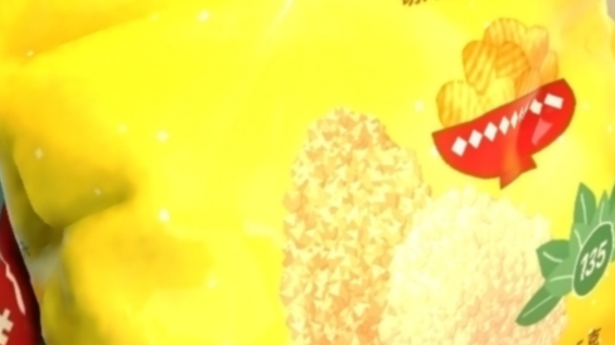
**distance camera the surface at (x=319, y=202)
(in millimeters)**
Maybe 192 millimeters.

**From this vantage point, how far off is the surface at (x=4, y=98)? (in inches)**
The depth is 7.5 inches.

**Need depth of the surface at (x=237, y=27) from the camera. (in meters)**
The camera is 0.186 meters from the surface at (x=237, y=27).

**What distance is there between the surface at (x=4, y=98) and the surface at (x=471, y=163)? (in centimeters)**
It comes to 9.2 centimeters.

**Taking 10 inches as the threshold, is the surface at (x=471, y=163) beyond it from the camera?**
no

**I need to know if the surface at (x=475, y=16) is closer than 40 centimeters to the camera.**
yes

